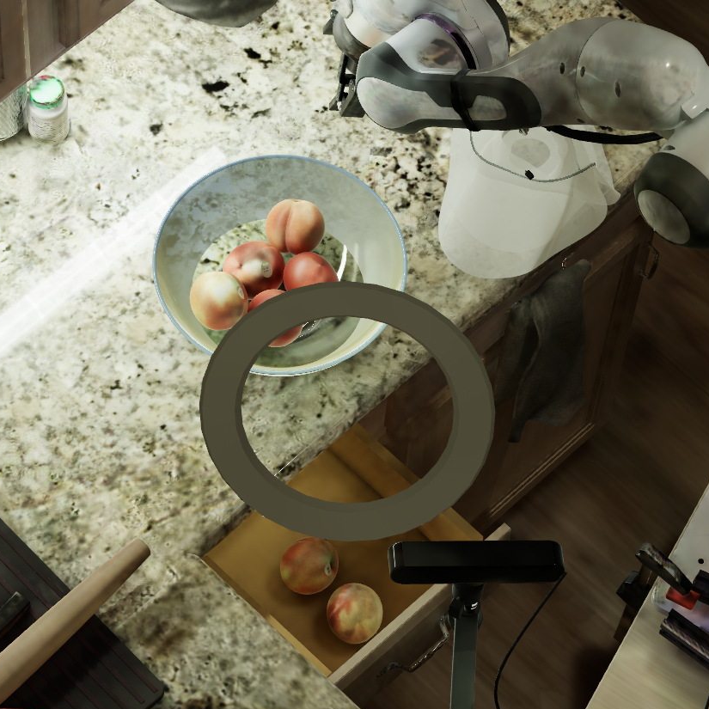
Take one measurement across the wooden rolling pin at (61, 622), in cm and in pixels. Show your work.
Real span ≈ 3.8 cm
Edge pixels: (49, 609), (73, 634)
Span in pixels = √((73 − 49)² + (634 − 609)²) = 35 px
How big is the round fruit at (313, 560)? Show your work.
Real span ≈ 6.9 cm
Edge pixels: (288, 586), (330, 544)
Span in pixels = √((330 − 288)² + (586 − 544)²) = 59 px
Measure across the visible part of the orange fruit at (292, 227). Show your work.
Real span ≈ 6.8 cm
Edge pixels: (265, 227), (324, 227)
Span in pixels = 324 − 265 = 59 px
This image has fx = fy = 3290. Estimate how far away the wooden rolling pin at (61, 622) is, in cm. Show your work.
Distance from the camera = focal length × real span / span in pixels = 3290 × 3.8 / 35 = 357.2 cm
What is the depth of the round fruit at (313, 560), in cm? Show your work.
Distance from the camera = focal length × real span / span in pixels = 3290 × 6.9 / 59 = 384.8 cm
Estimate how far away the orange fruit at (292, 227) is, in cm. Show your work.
Distance from the camera = focal length × real span / span in pixels = 3290 × 6.8 / 59 = 379.2 cm
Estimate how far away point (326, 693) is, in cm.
360.5
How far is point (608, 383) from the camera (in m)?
4.562
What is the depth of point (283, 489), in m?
2.015
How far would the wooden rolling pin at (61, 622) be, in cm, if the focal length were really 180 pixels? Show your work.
Distance from the camera = focal length × real span / span in pixels = 180 × 3.8 / 35 = 19.5 cm
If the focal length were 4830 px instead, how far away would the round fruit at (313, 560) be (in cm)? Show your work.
Distance from the camera = focal length × real span / span in pixels = 4830 × 6.9 / 59 = 564.9 cm
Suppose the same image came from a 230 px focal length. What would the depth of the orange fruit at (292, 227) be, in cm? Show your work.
Distance from the camera = focal length × real span / span in pixels = 230 × 6.8 / 59 = 26.5 cm
